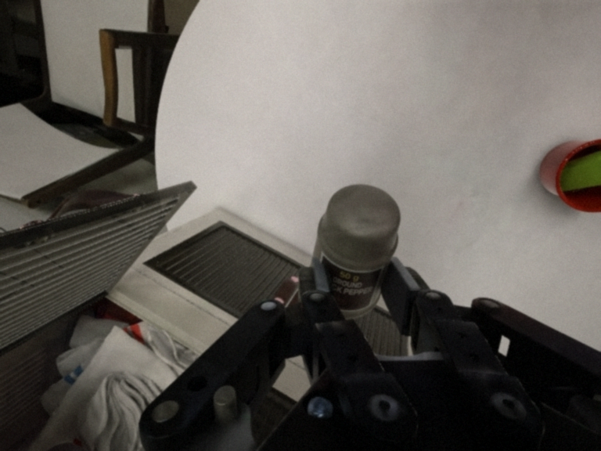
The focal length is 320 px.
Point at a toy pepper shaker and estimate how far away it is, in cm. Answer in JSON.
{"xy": [365, 211], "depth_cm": 13.4}
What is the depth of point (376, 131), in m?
0.54
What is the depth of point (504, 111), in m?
0.48
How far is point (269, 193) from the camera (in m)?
0.63
